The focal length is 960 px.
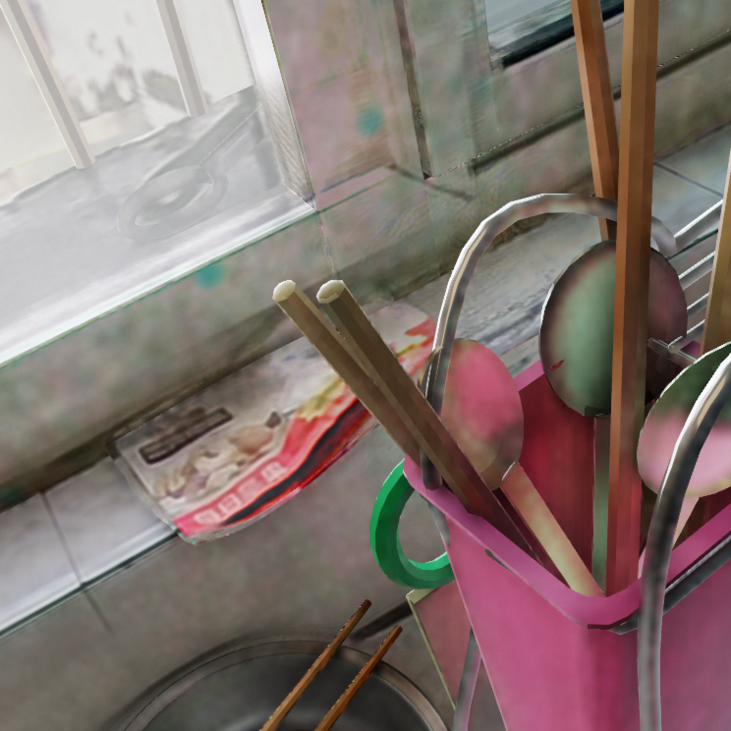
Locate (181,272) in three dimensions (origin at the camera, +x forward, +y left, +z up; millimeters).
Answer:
(516, 99, 50)

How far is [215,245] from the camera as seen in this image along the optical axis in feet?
1.74

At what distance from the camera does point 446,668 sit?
0.28 metres

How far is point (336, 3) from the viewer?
18.99 inches

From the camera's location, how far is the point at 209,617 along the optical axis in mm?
533

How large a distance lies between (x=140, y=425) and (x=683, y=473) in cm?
44.1

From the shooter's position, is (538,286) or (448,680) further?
(538,286)

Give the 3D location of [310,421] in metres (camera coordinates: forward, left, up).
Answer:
(0.518, 0.030, -0.030)

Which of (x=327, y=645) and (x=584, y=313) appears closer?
(x=584, y=313)

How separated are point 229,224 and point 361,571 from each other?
22.2cm

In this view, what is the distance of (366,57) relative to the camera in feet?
1.66

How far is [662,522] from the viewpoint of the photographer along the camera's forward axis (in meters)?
0.15

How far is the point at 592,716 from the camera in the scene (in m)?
0.19

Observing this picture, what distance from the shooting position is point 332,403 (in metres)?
0.52

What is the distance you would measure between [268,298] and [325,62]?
133 mm

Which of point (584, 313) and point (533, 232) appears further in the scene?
point (533, 232)

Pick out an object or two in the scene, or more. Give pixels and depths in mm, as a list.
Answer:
- packet (270, 453): 506 mm
- chopstick (618, 543): 206 mm

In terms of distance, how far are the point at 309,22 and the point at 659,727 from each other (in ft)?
1.28
